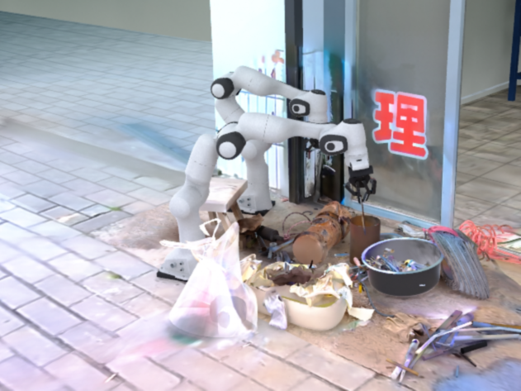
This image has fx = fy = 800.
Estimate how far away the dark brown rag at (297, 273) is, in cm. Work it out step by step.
Actual span ≈ 21.7 cm
Edge pixels: (270, 279), (326, 268)
Span in the image = sqrt((326 - 270)^2 + (279 - 268)^2) = 57 px
Distance from the camera = focal length * actual span / span in the image = 800 * 21.7 / 57 = 304.6 cm
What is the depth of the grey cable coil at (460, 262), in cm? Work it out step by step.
Actual span ≈ 30.6 cm
Edge pixels: (445, 226), (475, 296)
Span in the image = sqrt((475 - 445)^2 + (296 - 226)^2) = 76 px
Distance from the camera = focal length * actual span / span in the image = 800 * 30.6 / 76 = 322.1 cm
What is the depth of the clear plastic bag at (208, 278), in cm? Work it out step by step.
Actual span ≈ 42.3 cm
Edge pixels: (202, 224), (216, 337)
Span in the image = sqrt((216 - 202)^2 + (337 - 224)^2) = 114 px
Distance from the camera = focal length * actual span / span in the image = 800 * 42.3 / 114 = 296.8 cm
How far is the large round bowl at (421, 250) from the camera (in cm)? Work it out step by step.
Actual span ≈ 31.3 cm
Edge pixels: (358, 267), (439, 267)
Span in the image = 439 - 358 = 81 px
Distance from the camera = focal length * actual span / span in the image = 800 * 31.3 / 81 = 309.1 cm
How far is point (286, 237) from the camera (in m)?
3.701
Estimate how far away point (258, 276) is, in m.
3.206
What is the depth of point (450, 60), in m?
3.493
